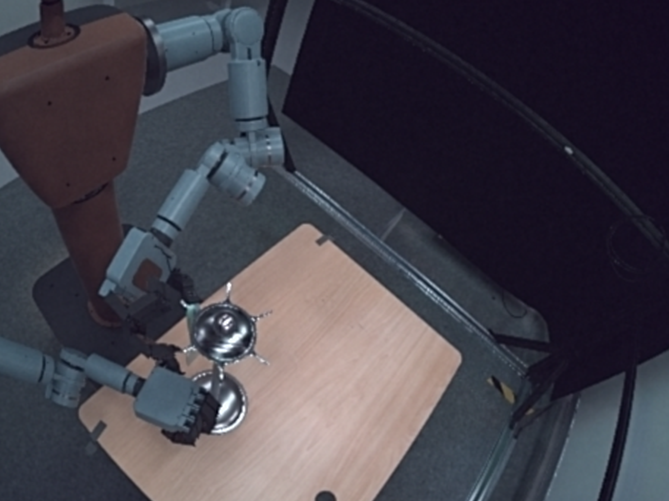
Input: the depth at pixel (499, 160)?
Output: 1725 millimetres
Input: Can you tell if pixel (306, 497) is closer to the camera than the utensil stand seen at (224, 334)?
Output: Nope
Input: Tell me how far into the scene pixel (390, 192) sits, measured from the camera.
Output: 2241 millimetres
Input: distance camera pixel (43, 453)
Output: 969 millimetres
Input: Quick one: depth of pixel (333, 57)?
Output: 1944 millimetres
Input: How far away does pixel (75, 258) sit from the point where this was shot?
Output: 792 millimetres
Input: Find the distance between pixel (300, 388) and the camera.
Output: 843 millimetres
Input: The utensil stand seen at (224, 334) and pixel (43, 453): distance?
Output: 1208 millimetres
